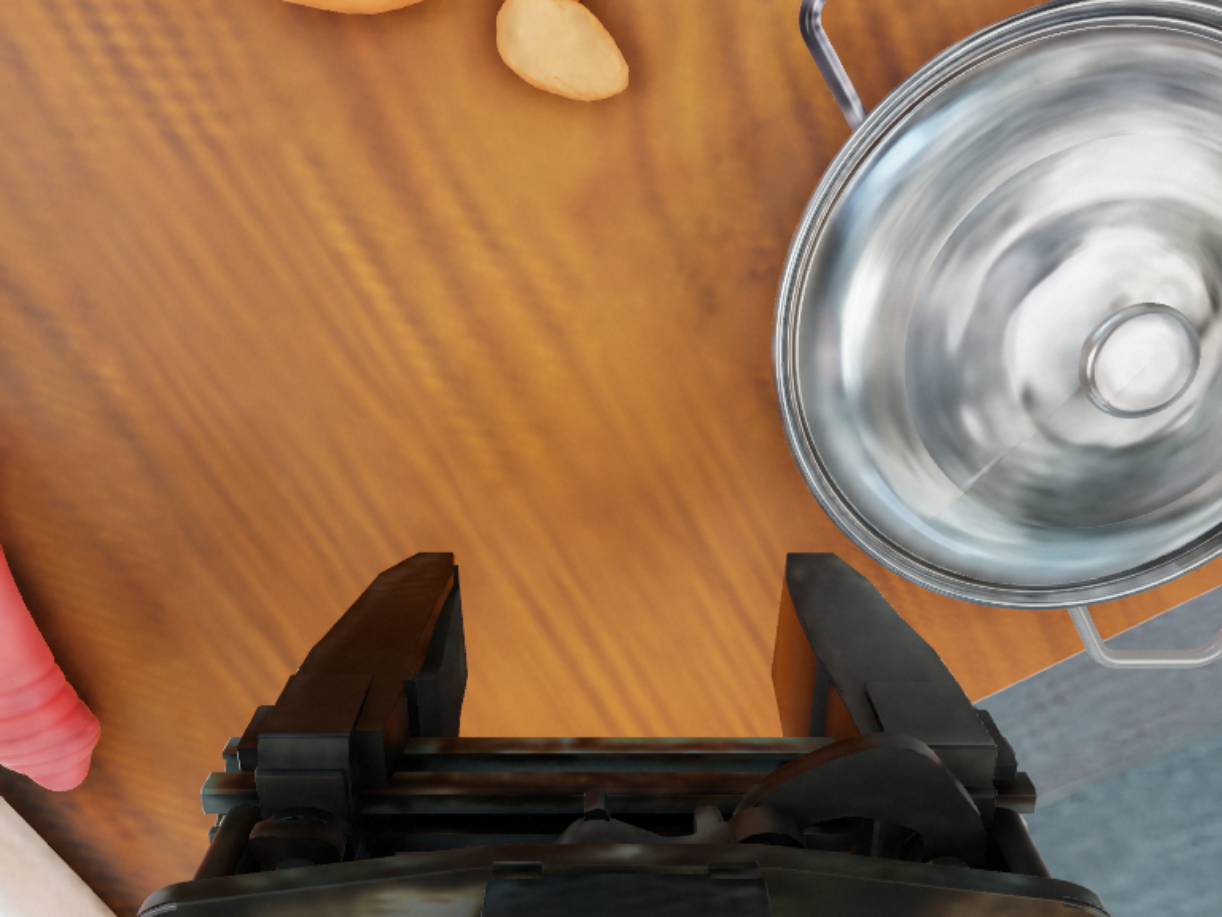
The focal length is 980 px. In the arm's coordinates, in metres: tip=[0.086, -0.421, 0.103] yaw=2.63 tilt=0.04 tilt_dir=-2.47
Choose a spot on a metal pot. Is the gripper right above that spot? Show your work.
Metal pot: pixel (815, 35)
Where the gripper would land: (615, 517)
Error right in the picture ~ 0.029 m
Error up in the picture ~ 0.090 m
Picture right, in the arm's axes = (cos(yaw), sin(yaw)) = (cos(2.63), sin(2.63)) = (-0.872, 0.490)
Picture up, in the arm's axes = (-sin(yaw), cos(yaw)) = (-0.490, -0.872)
Move = error right * picture right + error up * picture up = 0.029 * (-0.872, 0.490) + 0.090 * (-0.490, -0.872) = (-0.069, -0.064) m
New position = tip + move = (0.086, -0.421) + (-0.069, -0.064) = (0.017, -0.485) m
Length of the move = sqrt((-0.069)**2 + (-0.064)**2) = 0.094 m
Lined up (within 0.02 m)? 0.094 >= 0.02, so no
